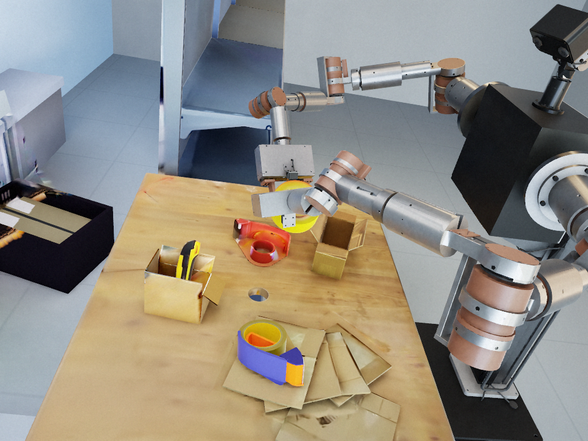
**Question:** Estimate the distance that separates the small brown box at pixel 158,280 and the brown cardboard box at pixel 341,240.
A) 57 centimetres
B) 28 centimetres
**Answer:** A

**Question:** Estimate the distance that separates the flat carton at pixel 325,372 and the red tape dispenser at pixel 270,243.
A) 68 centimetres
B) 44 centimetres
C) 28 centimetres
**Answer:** B

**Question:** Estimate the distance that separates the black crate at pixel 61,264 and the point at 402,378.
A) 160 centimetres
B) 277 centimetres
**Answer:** A

